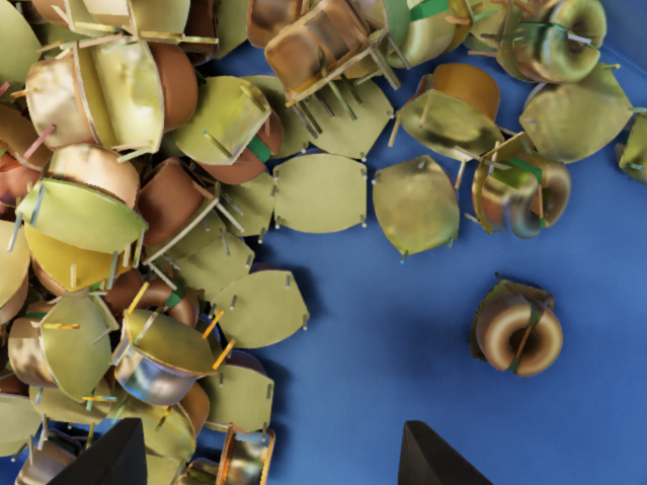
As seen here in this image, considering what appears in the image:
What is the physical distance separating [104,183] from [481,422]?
0.178 metres

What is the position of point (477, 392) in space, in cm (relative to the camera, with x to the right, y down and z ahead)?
(5.9, 5.8, 28.2)

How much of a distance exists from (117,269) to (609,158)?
0.566ft

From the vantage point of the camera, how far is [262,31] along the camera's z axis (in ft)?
0.705

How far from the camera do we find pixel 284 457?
0.941 ft

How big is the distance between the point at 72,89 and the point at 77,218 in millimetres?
34

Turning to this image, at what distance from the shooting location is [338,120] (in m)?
0.237

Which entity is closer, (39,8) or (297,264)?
(39,8)

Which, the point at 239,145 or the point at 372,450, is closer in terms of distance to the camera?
the point at 239,145

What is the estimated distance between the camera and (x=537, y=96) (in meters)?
0.237

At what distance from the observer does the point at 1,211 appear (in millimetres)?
212

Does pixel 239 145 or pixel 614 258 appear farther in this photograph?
pixel 614 258

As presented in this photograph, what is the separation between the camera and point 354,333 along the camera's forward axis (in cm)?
27.5

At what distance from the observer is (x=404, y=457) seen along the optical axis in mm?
114

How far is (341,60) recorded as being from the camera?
0.191 m

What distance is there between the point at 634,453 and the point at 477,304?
0.291 ft

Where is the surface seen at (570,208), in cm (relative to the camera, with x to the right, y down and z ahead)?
(8.8, -1.2, 26.5)

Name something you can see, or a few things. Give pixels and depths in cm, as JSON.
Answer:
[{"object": "copper coil", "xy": [498, 332], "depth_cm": 24.5}]
